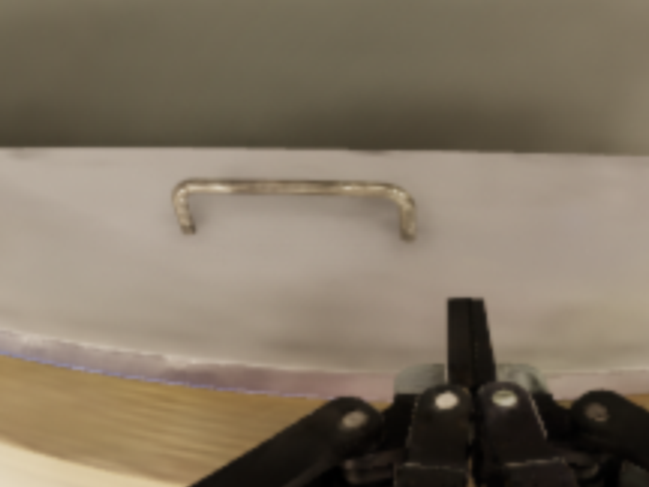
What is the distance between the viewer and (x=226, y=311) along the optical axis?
0.224 meters

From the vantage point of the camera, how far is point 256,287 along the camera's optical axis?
0.762 feet

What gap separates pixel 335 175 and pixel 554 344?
13.8cm

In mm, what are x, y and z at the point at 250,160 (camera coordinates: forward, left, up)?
(300, 40, 43)

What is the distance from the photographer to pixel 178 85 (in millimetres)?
342

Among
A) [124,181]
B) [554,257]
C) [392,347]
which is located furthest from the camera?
[124,181]

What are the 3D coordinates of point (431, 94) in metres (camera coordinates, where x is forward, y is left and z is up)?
(0.319, -0.061, 0.086)

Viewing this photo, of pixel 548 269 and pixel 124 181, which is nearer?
pixel 548 269

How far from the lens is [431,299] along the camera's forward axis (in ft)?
0.714

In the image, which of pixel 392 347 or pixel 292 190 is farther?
pixel 292 190

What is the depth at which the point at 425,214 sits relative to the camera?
254mm

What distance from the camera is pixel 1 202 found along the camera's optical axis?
0.295 meters

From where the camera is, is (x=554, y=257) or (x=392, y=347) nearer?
(x=392, y=347)

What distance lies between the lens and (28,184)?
305 millimetres

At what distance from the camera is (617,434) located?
94 millimetres

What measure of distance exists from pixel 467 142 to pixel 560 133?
0.192ft

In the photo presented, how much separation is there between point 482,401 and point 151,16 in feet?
0.965

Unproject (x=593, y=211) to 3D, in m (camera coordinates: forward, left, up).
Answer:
(0.243, -0.124, 0.013)

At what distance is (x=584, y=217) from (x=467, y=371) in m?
0.153

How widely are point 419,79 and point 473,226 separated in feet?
0.364

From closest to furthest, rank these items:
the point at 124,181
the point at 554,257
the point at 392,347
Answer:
the point at 392,347 < the point at 554,257 < the point at 124,181

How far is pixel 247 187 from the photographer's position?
0.235 m
